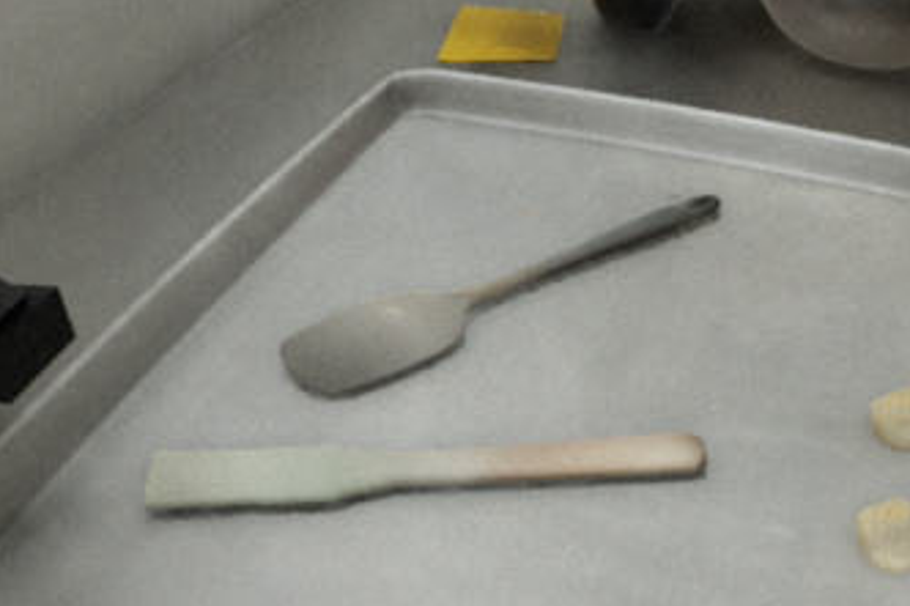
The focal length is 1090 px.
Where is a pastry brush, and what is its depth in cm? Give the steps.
Position in the image: (349, 467)
Opposite edges: (145, 481), (706, 456)
Span in the image = sqrt((706 - 145)^2 + (481 - 456)^2) = 562 px
Actual span: about 22.5 cm
Distance from the camera = focal length * actual span / span in the image = 1090 * 22.5 / 562 = 43.6 cm
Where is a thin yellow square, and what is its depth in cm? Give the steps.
Position in the image: (522, 42)
Opposite edges: (450, 34), (561, 34)
Span in the image = 561 - 450 = 111 px
Actual span: about 8.9 cm
Distance from the camera = focal length * actual span / span in the image = 1090 * 8.9 / 111 = 87.4 cm
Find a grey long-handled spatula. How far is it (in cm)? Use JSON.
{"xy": [407, 322], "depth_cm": 50.3}
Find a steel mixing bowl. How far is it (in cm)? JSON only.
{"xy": [889, 23], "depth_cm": 77.1}
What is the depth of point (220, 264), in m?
0.526
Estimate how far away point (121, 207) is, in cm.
60.3
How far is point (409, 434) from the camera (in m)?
0.451
